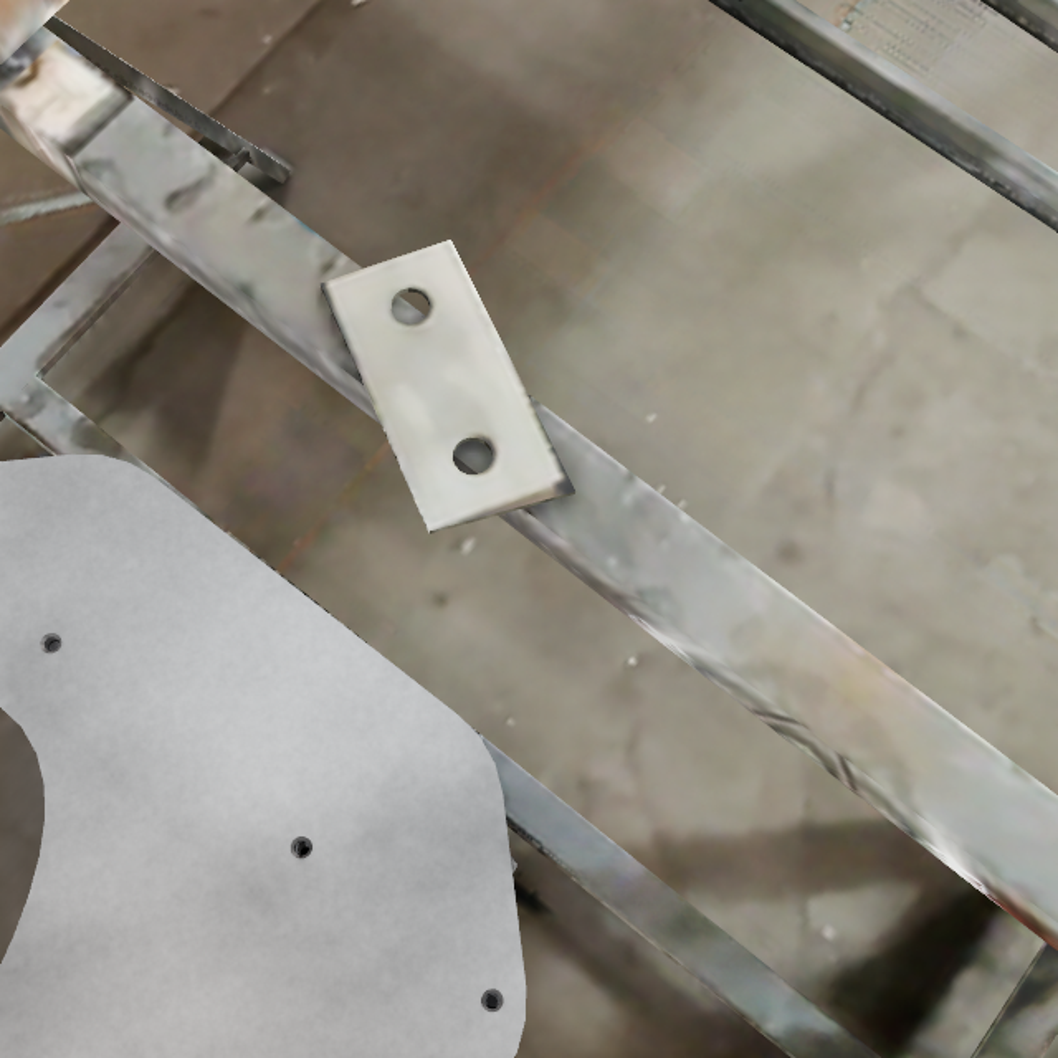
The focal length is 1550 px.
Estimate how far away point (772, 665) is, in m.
0.51
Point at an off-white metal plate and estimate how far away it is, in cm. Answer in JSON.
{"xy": [448, 351], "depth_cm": 53.2}
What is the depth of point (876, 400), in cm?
143.8
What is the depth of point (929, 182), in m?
1.51
